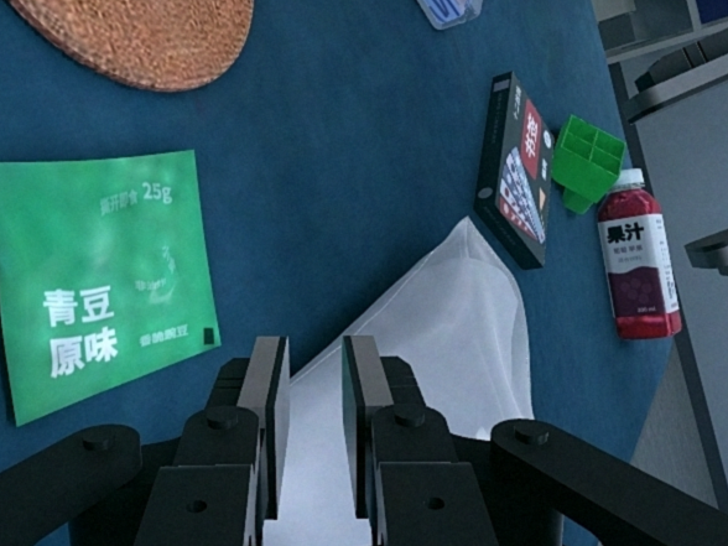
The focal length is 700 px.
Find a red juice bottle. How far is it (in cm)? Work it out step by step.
Position in the image: (625, 214)
Opposite edges: (624, 184), (650, 339)
Size in pixels = sqrt((650 - 624)^2 + (339 - 184)^2) = 157 px
True size ≈ 16.8 cm
Distance = focal length * true size / size in pixels = 700 * 16.8 / 157 = 74.9 cm
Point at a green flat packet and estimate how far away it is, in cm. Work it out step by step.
Position in the image: (133, 250)
Opposite edges: (87, 161), (118, 384)
Size in pixels = sqrt((118 - 87)^2 + (384 - 161)^2) = 225 px
True size ≈ 8.7 cm
Distance = focal length * true size / size in pixels = 700 * 8.7 / 225 = 27.1 cm
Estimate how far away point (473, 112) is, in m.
0.570
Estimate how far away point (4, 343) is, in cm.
23.3
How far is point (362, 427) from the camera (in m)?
0.122
